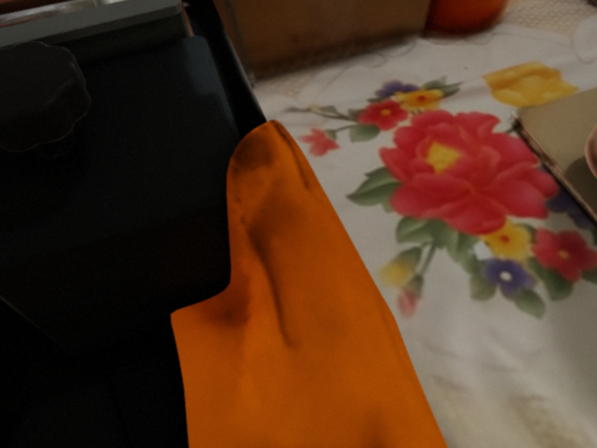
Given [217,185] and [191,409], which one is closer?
[217,185]

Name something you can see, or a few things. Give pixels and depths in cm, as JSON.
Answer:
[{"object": "orange cloth", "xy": [314, 316], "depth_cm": 21.6}]

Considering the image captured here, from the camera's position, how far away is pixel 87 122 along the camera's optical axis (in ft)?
0.649

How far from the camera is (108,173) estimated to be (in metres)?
0.192

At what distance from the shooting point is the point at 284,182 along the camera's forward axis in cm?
18.5

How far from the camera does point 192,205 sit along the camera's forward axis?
0.192m

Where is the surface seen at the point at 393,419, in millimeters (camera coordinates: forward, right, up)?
(223, 44, -90)

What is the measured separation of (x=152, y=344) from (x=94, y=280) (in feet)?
0.223

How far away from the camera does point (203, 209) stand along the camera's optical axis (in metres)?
0.193

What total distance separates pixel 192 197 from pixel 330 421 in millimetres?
117

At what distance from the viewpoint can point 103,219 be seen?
186mm

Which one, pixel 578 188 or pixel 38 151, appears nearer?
pixel 38 151

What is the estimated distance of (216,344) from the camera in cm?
23.8

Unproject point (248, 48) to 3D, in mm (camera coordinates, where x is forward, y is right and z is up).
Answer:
(384, -41, 143)

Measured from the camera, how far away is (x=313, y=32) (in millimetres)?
393

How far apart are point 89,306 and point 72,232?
0.053 m

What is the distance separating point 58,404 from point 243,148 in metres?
0.177

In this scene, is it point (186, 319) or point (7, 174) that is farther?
point (186, 319)
